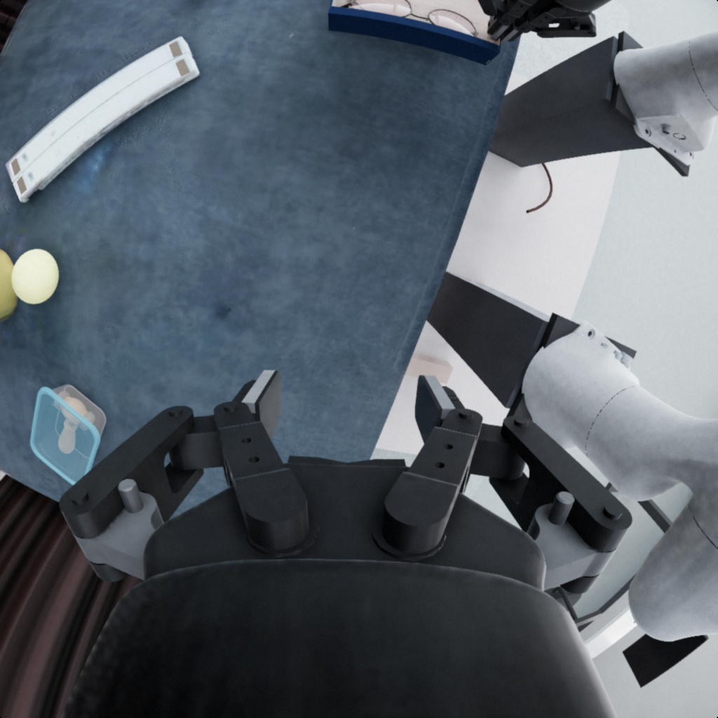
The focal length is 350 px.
is the yellow ball near (x=31, y=271) nearer to camera compared to pixel (x=160, y=393)
Options: Yes | No
Answer: Yes
is pixel (x=146, y=309) nearer to camera compared to pixel (x=430, y=396)
Options: No | Yes
Answer: No
is pixel (x=198, y=670) nearer to camera compared to the long white flat bar near (x=127, y=101)
Options: No | Yes
Answer: Yes
does the camera sit more than 9 inches from pixel (x=294, y=421)
Options: Yes | No
Answer: Yes
At what distance from the camera does pixel (x=675, y=121) appear?
Options: 5.9 inches | 10.2 inches | 17.8 inches
Answer: 10.2 inches
What depth would a depth sensor at the camera report for pixel (x=177, y=397)?
Options: 39.0 inches | 25.8 inches | 11.3 inches | 17.1 inches
Answer: 17.1 inches
If you stretched a string from the yellow ball near (x=31, y=271) straight to the long white flat bar near (x=127, y=101), how long would it be?
Options: 4.2 inches | 14.0 inches | 9.3 inches | 6.2 inches
Answer: 9.3 inches
